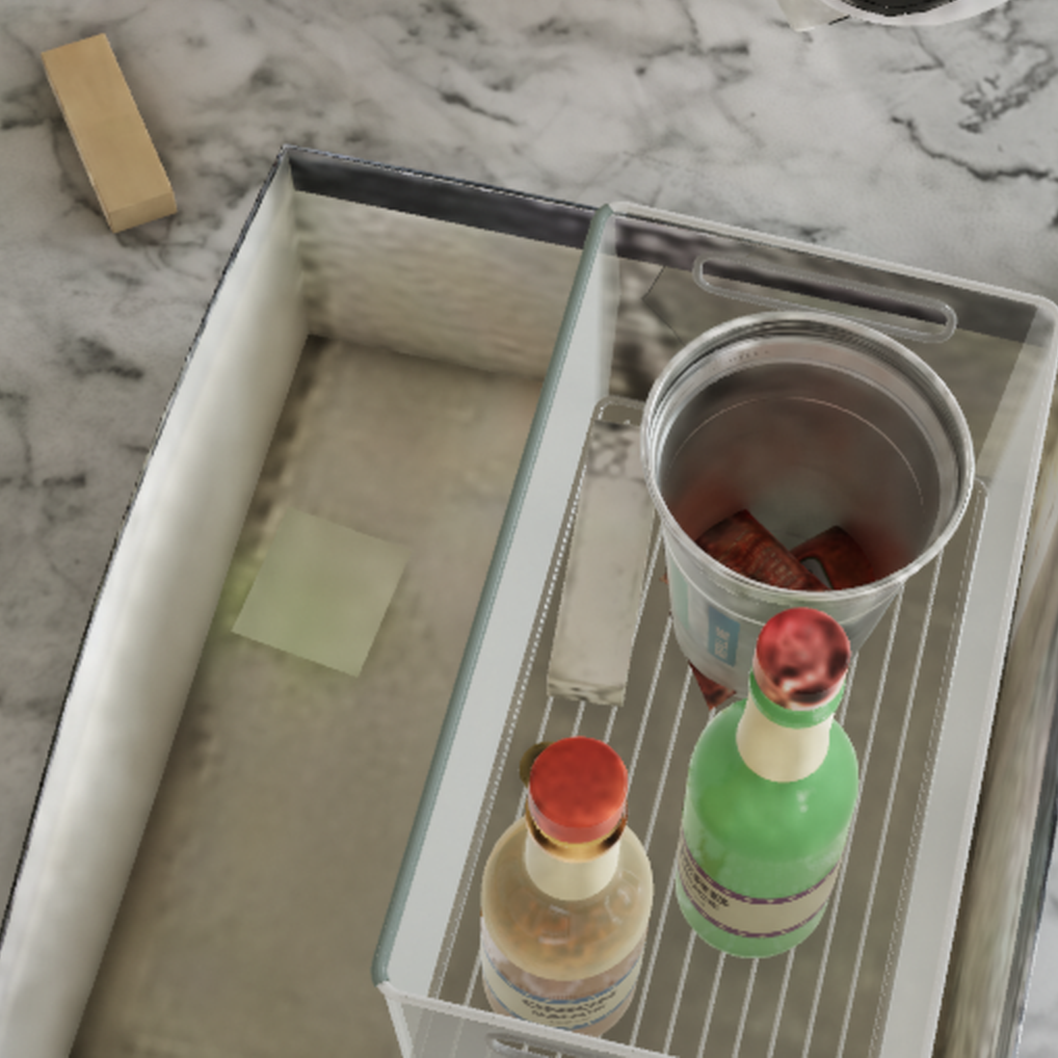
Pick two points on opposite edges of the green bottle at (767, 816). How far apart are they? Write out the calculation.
Real size ≈ 4.8 cm
Edges: (683, 801), (848, 831)
Size in pixels = √((848 − 683)² + (831 − 801)²) = 168 px
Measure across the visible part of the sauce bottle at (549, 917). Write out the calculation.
Real size ≈ 4.7 cm
Edges: (480, 916), (648, 919)
Size in pixels = √((648 − 480)² + (919 − 916)²) = 168 px
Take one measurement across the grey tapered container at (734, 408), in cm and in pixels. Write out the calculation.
Real size ≈ 9.5 cm
Edges: (661, 523), (974, 461)
Size in pixels = √((974 − 661)² + (523 − 461)²) = 319 px
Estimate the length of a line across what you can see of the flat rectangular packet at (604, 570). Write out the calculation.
Real size ≈ 9.8 cm
Edges: (583, 700), (629, 424)
Size in pixels = √((629 − 583)² + (700 − 424)²) = 280 px
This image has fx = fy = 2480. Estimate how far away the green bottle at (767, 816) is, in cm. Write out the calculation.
Distance = focal length × real size / size in pixels = 2480 × 4.8 / 168 = 70.9 cm
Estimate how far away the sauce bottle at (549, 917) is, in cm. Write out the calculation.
Distance = focal length × real size / size in pixels = 2480 × 4.7 / 168 = 69.4 cm
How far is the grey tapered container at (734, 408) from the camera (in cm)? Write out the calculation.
Distance = focal length × real size / size in pixels = 2480 × 9.5 / 319 = 73.9 cm
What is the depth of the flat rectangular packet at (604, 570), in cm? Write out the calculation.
Distance = focal length × real size / size in pixels = 2480 × 9.8 / 280 = 86.8 cm
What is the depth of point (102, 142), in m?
0.89
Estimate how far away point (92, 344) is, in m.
0.87
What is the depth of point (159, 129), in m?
0.91
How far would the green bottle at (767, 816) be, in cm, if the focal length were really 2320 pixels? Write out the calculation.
Distance = focal length × real size / size in pixels = 2320 × 4.8 / 168 = 66.3 cm
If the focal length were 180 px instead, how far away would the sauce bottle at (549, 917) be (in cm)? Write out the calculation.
Distance = focal length × real size / size in pixels = 180 × 4.7 / 168 = 5.0 cm
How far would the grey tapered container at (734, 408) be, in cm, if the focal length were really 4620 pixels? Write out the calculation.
Distance = focal length × real size / size in pixels = 4620 × 9.5 / 319 = 137.6 cm
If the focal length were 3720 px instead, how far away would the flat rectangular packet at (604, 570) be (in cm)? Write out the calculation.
Distance = focal length × real size / size in pixels = 3720 × 9.8 / 280 = 130.2 cm
